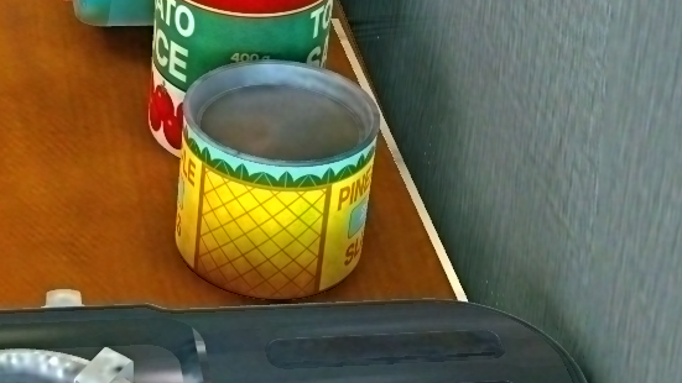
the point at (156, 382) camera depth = 57 centimetres.
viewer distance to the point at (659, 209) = 54 centimetres.
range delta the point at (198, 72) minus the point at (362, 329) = 11 centimetres.
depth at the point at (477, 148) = 70 centimetres.
